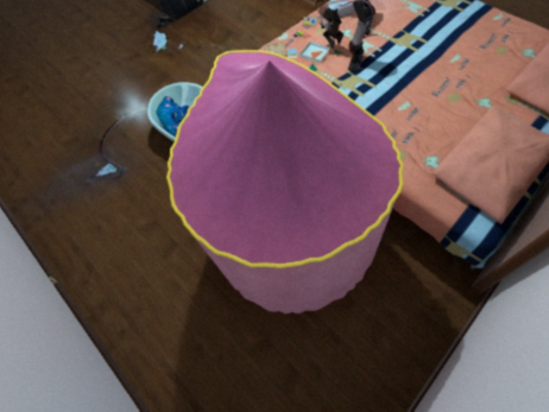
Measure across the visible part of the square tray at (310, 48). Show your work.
Physical size ≈ 17.2 cm
Opposite edges: (303, 48), (325, 55)
Size in pixels = √((325 − 303)² + (55 − 48)²) = 23 px
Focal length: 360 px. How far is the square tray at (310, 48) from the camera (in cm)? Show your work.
Depth = focal length × physical size ÷ size in pixels = 360 × 17.2 ÷ 23 = 269.2 cm
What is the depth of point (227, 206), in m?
1.419
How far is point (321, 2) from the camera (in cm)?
364.2
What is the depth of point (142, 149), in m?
2.775
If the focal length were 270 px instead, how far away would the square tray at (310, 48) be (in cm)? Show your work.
Depth = focal length × physical size ÷ size in pixels = 270 × 17.2 ÷ 23 = 201.9 cm
